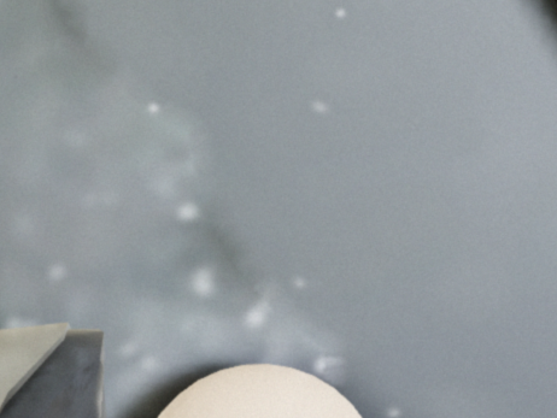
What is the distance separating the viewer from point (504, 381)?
146mm

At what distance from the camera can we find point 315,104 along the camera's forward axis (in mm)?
144

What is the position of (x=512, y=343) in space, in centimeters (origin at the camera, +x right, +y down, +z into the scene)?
(2.6, 1.5, 14.6)

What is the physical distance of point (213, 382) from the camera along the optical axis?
129 mm

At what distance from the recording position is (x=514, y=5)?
5.61 inches

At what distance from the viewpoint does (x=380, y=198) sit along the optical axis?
14.5 centimetres

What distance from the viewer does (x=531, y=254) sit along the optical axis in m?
0.145

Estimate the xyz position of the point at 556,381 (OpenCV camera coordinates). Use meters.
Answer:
(0.031, 0.019, 0.146)

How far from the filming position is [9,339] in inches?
3.79

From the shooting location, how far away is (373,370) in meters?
0.146

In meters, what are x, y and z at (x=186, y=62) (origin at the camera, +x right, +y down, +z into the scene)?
(-0.010, -0.016, 0.144)

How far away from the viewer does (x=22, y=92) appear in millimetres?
144
